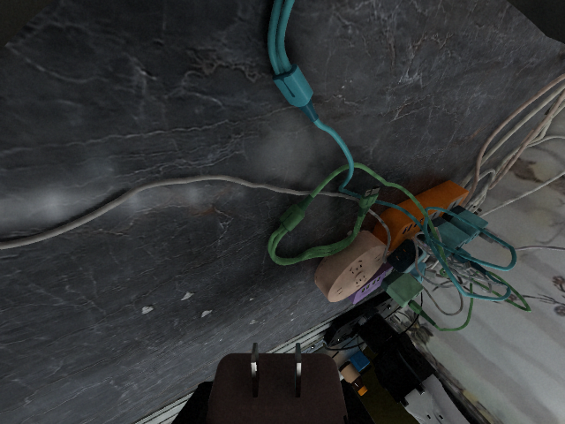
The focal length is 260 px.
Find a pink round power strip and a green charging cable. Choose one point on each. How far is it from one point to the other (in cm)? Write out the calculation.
Pink round power strip: pixel (355, 261), depth ≈ 29.2 cm
Green charging cable: pixel (295, 215), depth ≈ 20.4 cm
Gap across the image ≈ 9.0 cm
Depth gap = 29.2 - 20.4 = 8.8 cm
Total distance = √(gap across the image² + depth gap²) = √(9.0² + 8.8²) = 12.6 cm
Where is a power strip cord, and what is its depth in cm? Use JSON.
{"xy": [473, 189], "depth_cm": 40.9}
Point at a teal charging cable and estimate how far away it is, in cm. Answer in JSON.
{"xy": [302, 92], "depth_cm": 13.1}
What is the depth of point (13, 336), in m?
0.15
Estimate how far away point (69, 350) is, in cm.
17.5
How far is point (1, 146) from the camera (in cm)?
9.6
